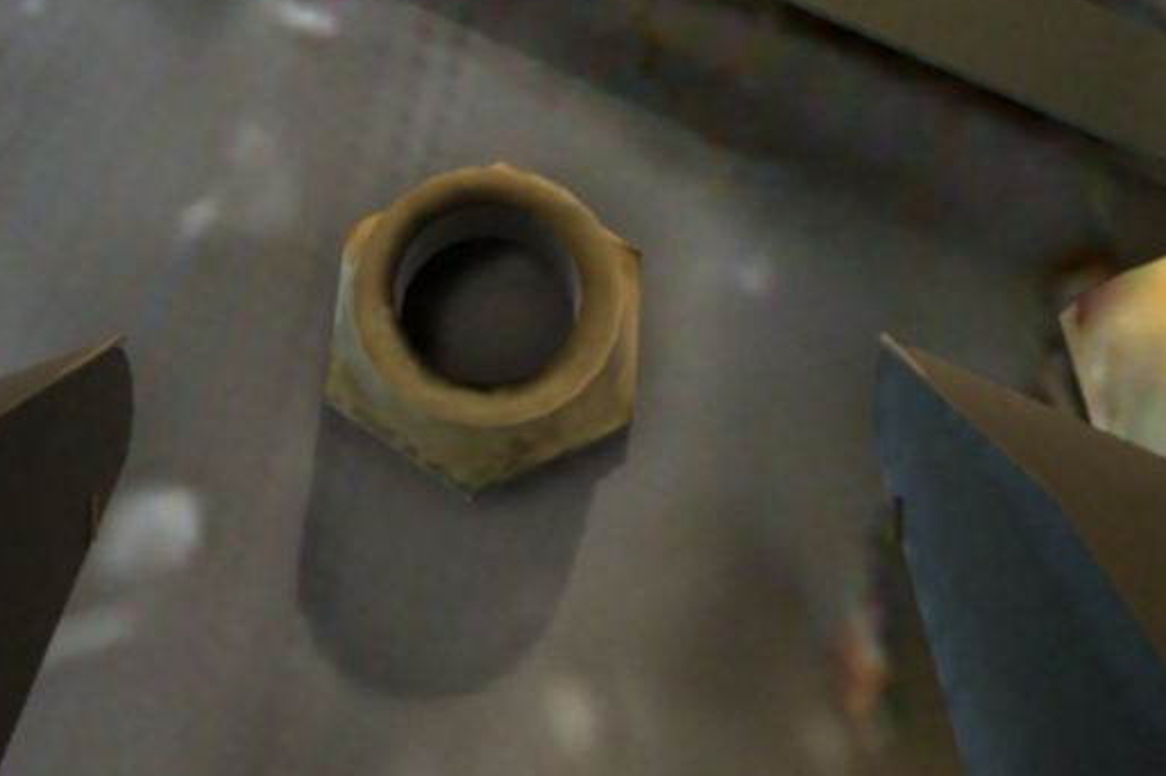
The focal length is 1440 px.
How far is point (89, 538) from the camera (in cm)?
8.2
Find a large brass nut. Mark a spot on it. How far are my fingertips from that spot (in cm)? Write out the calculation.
Where the fingertips would meet: pixel (495, 365), depth ≈ 9.2 cm
Large brass nut: pixel (491, 427), depth ≈ 10.8 cm
Forward = object depth − fingertip depth = 10.8 − 9.2 = 1.6 cm
Right of the fingertips ≈ -0.1 cm
Down from the fingertips ≈ 0.7 cm
Distance = √(forward² + right² + down²) = √(1.6² + (-0.1)² + 0.7²) = 1.7 cm
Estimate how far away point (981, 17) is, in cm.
12.4
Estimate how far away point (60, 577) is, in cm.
7.8
